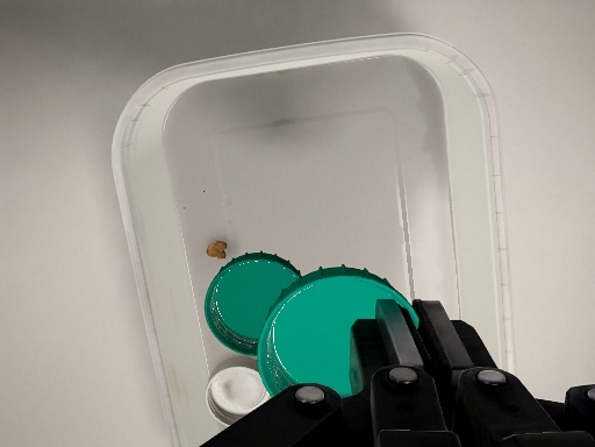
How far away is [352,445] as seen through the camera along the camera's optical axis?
0.378 ft

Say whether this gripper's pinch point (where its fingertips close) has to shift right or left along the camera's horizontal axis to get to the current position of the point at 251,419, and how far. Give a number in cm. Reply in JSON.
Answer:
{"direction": "left", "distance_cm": 3.5}

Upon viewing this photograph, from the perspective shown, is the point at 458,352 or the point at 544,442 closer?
the point at 544,442

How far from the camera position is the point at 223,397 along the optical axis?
26.9 centimetres

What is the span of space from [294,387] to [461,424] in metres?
0.032

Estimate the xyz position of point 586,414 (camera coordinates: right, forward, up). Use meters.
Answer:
(0.050, 0.113, -0.033)

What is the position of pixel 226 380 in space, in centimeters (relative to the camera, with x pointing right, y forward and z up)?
(-2.9, 26.7, -6.4)

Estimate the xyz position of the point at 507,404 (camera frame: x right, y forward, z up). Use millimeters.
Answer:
(37, 114, -32)

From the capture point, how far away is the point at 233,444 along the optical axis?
103 millimetres

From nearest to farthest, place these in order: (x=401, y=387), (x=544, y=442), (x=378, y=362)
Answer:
(x=544, y=442)
(x=401, y=387)
(x=378, y=362)

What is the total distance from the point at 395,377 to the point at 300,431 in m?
0.023

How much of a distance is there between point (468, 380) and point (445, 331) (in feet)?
0.079

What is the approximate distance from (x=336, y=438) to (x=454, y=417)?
2.5cm

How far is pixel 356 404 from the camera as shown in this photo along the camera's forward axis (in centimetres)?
12.4

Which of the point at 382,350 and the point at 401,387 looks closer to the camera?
the point at 401,387

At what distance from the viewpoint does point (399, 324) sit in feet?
0.490

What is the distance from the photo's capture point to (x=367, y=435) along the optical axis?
0.380 ft

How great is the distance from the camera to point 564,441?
96mm

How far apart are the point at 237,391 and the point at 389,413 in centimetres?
16.6

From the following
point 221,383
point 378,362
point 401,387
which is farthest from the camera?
point 221,383

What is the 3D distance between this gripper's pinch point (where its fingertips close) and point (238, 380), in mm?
116

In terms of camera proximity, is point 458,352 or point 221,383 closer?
point 458,352

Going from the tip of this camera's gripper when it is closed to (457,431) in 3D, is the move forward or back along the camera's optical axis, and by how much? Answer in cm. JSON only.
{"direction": "back", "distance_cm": 4.5}

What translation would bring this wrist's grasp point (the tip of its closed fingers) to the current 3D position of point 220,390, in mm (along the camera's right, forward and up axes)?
(-59, 100, -39)

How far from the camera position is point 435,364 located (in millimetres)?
138

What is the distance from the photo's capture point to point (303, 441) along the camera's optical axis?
10.5 centimetres
